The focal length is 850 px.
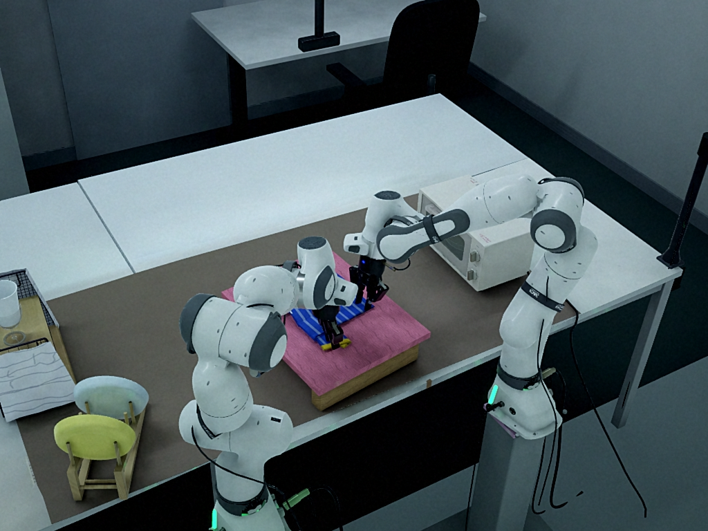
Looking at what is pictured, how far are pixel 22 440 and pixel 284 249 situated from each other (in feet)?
3.382

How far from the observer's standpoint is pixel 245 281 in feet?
5.576

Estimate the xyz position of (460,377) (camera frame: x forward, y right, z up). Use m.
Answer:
(3.435, 0.428, -0.450)

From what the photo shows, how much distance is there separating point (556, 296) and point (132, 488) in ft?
3.736

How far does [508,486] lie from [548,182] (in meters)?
0.975

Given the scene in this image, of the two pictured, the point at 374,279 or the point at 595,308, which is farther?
the point at 595,308

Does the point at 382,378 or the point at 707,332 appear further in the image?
the point at 707,332

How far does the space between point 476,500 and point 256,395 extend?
0.855 meters

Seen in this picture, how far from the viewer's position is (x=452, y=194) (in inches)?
108.48

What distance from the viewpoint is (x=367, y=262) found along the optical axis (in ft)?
7.560

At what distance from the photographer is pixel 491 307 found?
2626 millimetres

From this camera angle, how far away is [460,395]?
335.7 cm

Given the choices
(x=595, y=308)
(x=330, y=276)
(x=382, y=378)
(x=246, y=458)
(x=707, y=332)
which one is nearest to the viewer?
(x=246, y=458)

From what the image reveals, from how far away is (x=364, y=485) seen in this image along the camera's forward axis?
2997 millimetres

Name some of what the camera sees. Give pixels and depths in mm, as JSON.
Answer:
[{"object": "pink board", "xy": [355, 368], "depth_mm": 2242}, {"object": "stemmed glass", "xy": [6, 323], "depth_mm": 2165}, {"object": "wooden plate rack", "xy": [135, 425], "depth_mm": 2137}, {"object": "yellow plate", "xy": [101, 431], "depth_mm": 1907}]

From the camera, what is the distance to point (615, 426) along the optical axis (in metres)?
3.241

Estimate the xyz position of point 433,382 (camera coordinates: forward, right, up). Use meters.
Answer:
(2.382, 0.223, -0.326)

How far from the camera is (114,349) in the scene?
7.957 feet
